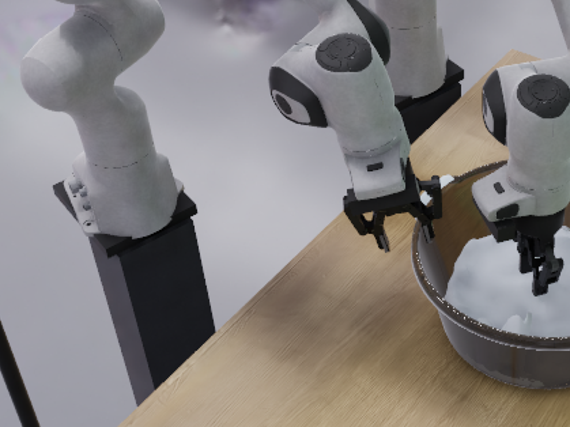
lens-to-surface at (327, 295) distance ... 1.87 m
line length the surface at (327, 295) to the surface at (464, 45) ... 1.85 m
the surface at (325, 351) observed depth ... 1.78 m
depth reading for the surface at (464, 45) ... 3.55 m
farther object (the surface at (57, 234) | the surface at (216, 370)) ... The surface at (57, 234)
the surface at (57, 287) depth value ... 2.95 m
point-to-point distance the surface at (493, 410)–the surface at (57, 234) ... 1.68 m
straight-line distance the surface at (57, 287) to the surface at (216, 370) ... 1.26 m
